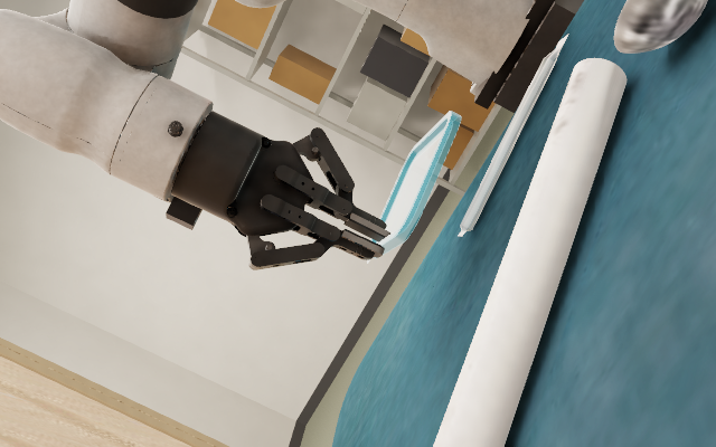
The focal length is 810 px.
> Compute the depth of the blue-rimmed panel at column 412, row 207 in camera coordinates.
Roughly 23.6 inches.
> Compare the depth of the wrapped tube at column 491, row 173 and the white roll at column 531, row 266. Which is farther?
The wrapped tube, by depth.
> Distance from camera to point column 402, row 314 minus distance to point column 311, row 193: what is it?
Roughly 10.6 inches farther from the camera.
